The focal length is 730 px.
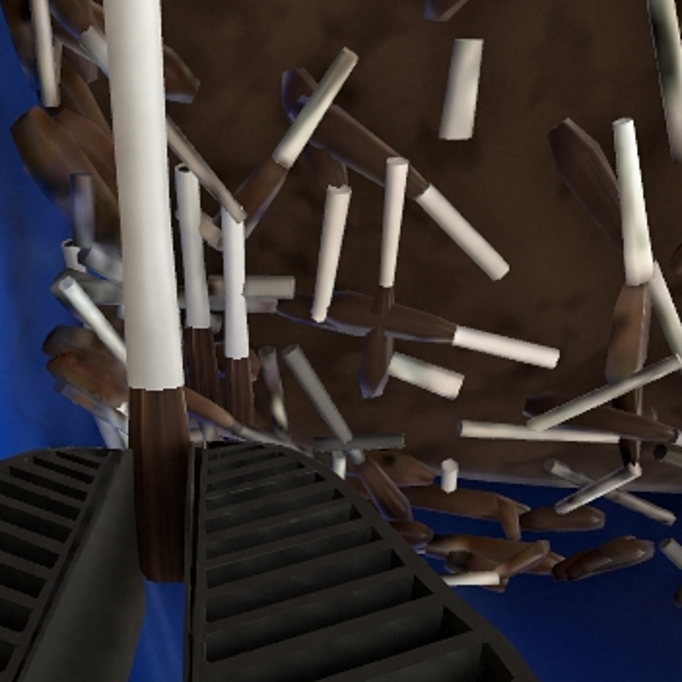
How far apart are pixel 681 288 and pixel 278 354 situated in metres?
0.098

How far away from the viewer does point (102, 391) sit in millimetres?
176

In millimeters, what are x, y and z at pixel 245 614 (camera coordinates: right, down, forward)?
(-7, 19, 50)

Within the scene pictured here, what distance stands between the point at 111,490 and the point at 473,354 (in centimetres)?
13.4

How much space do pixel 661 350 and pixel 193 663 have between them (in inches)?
6.30

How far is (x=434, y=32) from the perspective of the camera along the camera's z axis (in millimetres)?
147

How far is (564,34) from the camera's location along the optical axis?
14.3 cm

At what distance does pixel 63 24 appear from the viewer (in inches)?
5.27

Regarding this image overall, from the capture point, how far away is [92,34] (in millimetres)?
136

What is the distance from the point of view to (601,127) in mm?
151

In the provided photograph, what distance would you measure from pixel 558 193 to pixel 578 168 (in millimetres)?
24

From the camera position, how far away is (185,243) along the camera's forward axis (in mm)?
156

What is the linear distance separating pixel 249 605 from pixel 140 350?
2.9 centimetres

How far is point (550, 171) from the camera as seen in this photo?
15.6 cm

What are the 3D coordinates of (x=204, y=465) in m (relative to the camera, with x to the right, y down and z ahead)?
(-0.013, 0.012, 0.068)

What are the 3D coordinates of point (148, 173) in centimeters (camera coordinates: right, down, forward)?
(-1.7, -1.5, 6.4)

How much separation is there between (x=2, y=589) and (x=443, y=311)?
0.464 feet

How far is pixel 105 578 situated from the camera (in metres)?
0.064
